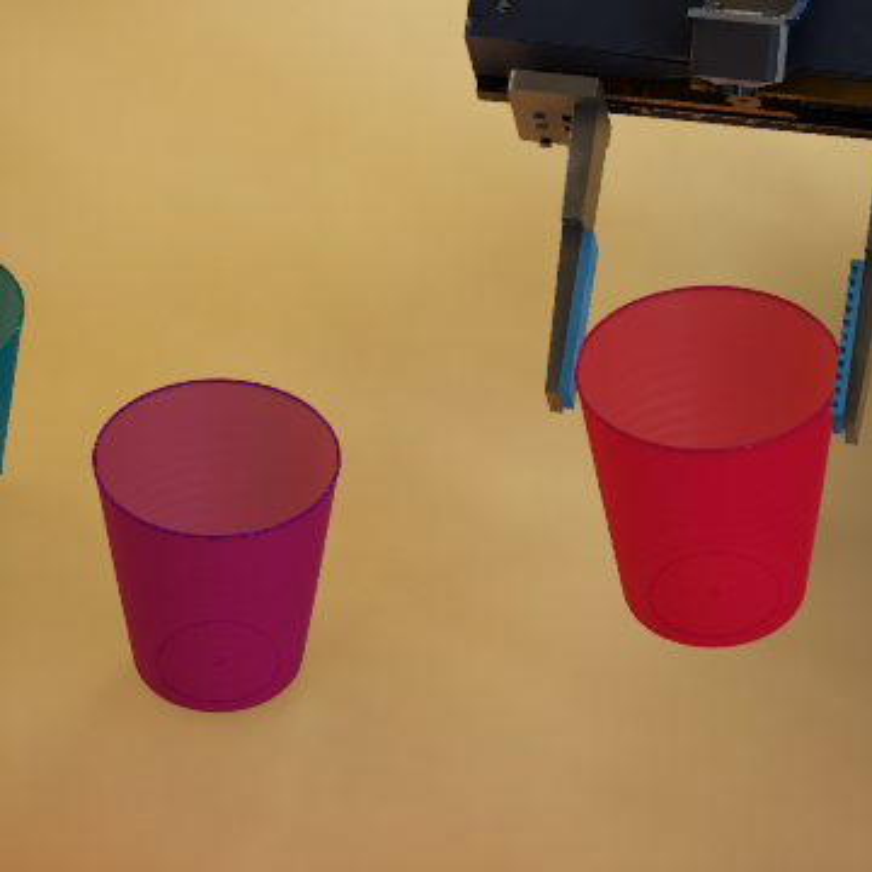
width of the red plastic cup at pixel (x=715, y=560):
0.07 m
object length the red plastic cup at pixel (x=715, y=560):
0.10 m
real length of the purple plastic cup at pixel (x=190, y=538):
0.10 m
